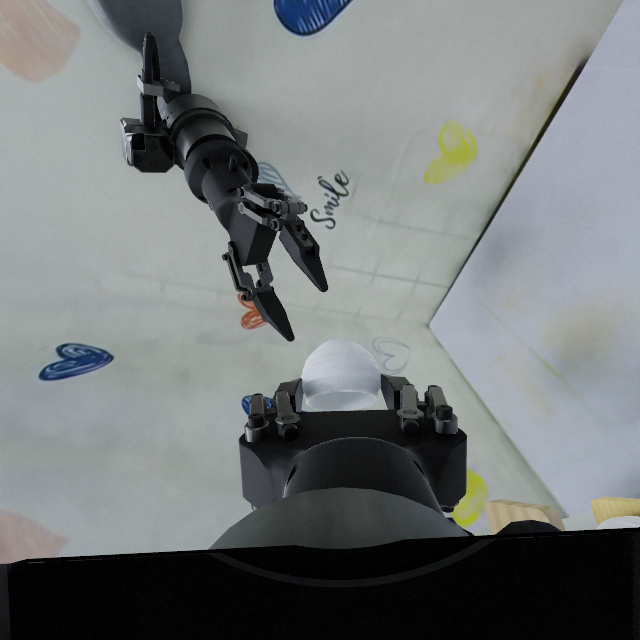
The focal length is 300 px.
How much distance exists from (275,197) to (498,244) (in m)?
0.362

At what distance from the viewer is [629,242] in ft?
1.001

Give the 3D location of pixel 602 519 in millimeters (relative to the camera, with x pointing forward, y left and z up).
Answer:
(208, -198, -140)

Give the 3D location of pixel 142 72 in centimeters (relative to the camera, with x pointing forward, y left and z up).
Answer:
(24.7, 14.8, 20.7)

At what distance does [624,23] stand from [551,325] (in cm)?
32.8

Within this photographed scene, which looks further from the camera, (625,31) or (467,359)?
(467,359)

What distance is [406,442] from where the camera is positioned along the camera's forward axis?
0.374 feet

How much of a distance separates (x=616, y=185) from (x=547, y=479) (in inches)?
13.84

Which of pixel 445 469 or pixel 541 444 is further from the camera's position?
pixel 541 444

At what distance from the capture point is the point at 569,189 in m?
0.359

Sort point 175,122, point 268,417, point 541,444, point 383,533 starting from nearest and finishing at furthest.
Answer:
point 383,533, point 268,417, point 175,122, point 541,444

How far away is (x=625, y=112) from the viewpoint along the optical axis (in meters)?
0.311

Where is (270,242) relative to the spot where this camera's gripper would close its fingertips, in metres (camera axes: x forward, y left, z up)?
(0.046, 0.064, 0.121)

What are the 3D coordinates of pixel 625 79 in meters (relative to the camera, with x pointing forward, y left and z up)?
(0.311, -0.321, 0.253)

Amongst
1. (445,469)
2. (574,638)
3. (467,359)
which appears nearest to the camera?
(574,638)

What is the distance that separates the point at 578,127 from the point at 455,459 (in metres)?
0.450

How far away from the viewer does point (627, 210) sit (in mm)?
307

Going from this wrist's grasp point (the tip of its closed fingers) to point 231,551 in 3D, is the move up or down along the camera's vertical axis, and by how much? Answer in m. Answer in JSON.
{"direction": "up", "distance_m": 0.036}

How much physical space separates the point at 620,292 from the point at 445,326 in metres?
0.255

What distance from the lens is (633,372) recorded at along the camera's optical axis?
0.983 ft

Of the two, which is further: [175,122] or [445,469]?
[175,122]

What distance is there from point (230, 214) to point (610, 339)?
41.7cm

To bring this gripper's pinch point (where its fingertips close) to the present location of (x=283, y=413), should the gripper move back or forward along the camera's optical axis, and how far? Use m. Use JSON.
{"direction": "back", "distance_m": 0.106}

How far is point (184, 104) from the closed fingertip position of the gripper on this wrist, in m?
0.307

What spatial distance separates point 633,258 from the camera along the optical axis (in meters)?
0.302

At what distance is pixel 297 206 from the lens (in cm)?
23.2

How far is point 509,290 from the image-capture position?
43.0cm
